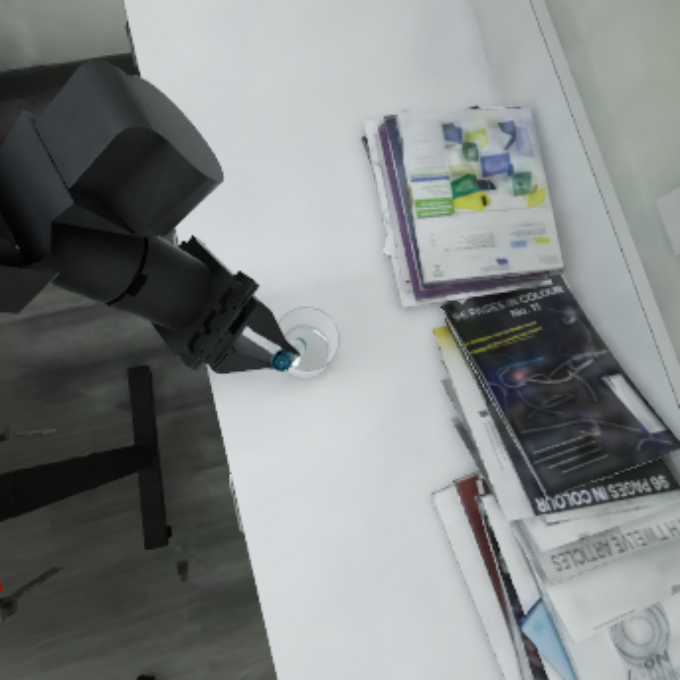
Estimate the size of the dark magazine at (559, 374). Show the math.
Real size ≈ 28.2 cm
Endpoints: (512, 290), (615, 474)
Apparent size = √((615 − 512)² + (474 − 290)²) = 211 px
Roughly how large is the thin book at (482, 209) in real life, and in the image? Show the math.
Real size ≈ 26.0 cm
Endpoints: (466, 111), (493, 276)
Apparent size = √((493 − 466)² + (276 − 111)²) = 167 px
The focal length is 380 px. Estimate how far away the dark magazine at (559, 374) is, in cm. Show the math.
Distance from the camera = focal length × real size / apparent size = 380 × 28.2 / 211 = 50.8 cm
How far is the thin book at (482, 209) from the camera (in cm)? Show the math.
Distance from the camera = focal length × real size / apparent size = 380 × 26.0 / 167 = 59.2 cm
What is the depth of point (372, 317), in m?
0.57
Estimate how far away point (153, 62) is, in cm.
59.4
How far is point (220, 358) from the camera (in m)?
0.28
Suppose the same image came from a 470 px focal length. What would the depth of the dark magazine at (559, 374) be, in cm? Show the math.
Distance from the camera = focal length × real size / apparent size = 470 × 28.2 / 211 = 62.8 cm
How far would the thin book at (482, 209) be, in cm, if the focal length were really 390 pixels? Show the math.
Distance from the camera = focal length × real size / apparent size = 390 × 26.0 / 167 = 60.7 cm
